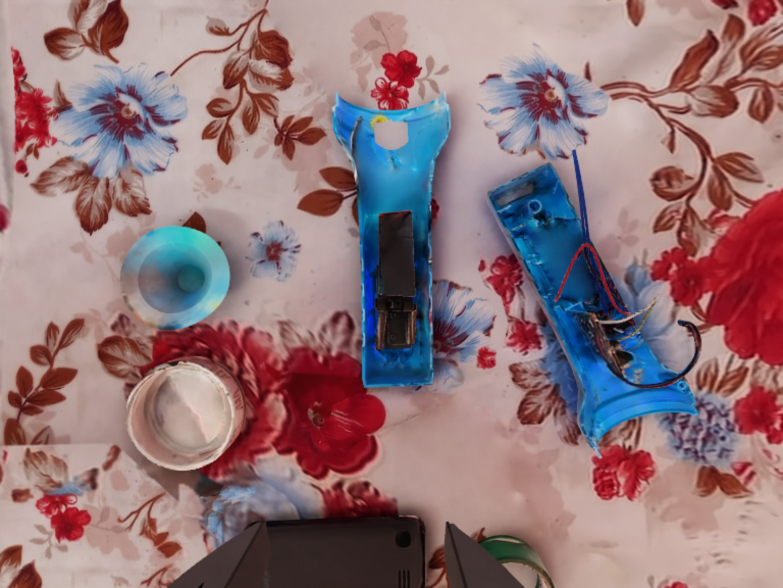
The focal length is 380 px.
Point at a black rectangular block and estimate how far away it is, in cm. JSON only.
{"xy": [394, 282], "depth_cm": 19.3}
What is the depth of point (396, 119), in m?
0.22
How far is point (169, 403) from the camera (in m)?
0.23
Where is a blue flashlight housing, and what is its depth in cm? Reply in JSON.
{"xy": [633, 373], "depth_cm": 21.9}
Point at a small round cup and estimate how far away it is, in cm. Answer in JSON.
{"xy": [159, 263], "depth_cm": 20.8}
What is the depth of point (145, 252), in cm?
20.0
